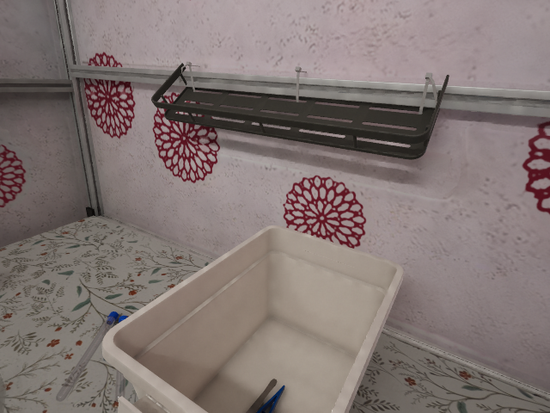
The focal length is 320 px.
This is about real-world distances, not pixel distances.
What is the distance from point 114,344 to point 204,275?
134 mm

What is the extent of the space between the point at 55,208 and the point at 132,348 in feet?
2.497

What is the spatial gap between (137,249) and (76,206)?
0.330m

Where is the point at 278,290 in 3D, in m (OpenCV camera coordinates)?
(0.005, 0.151, 0.571)

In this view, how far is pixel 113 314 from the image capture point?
55.5 centimetres

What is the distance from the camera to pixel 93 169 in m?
0.945

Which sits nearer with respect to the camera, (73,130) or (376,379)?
(376,379)

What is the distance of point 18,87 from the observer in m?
0.748

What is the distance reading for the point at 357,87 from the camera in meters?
0.477

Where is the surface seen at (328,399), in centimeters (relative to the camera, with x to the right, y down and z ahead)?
(7.5, 26.9, 44.2)

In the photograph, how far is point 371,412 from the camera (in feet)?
1.414

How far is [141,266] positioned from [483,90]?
70.8 cm

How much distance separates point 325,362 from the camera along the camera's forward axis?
1.637 ft

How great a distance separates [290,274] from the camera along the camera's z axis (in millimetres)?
551

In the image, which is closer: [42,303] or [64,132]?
[42,303]

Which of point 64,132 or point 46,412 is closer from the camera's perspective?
point 46,412

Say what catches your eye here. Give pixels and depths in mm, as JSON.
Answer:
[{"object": "metal tweezers", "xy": [256, 404], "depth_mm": 425}, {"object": "blue tweezers", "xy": [277, 396], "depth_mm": 433}, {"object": "clear tube", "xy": [83, 360], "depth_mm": 468}, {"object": "white plastic bin", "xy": [286, 286], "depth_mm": 559}]

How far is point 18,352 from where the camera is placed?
19.31 inches
